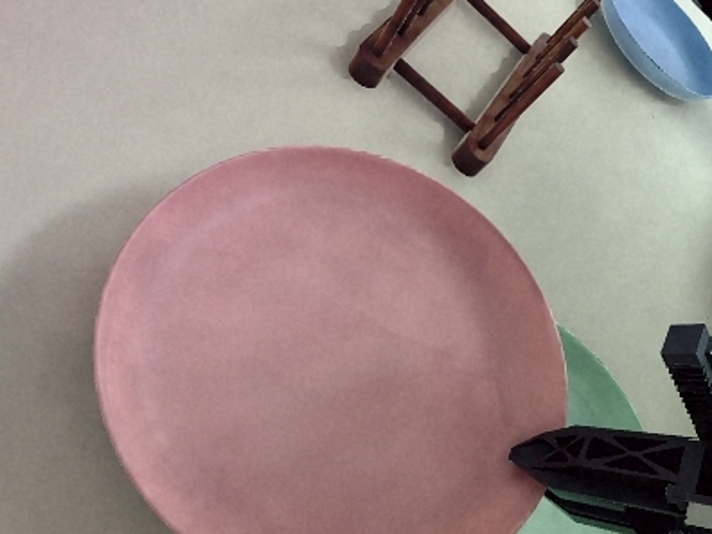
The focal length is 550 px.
1. need distance the pink plate at pixel column 374, row 452 to the wooden dish rack at pixel column 477, row 150
Approximately 9.4 inches
2. How far does the camera sit from the wooden dish rack at pixel column 477, row 150?
Approximately 15.0 inches
3. Is the distance from the camera to the pink plate at pixel column 374, row 452 smaller than the distance from the camera to the point at column 445, row 349?
Yes
4. Roughly how far is the point at column 445, row 349 from the blue plate at pixel column 664, row 47 in the actual scene?
Approximately 24.3 inches
5. Would you say the point at column 333, row 114 or the blue plate at pixel column 664, row 47 is farther from the camera?
The blue plate at pixel column 664, row 47
6. By what amount is the point at column 227, row 529 deeper than the point at column 707, row 489?
Approximately 1.1 inches
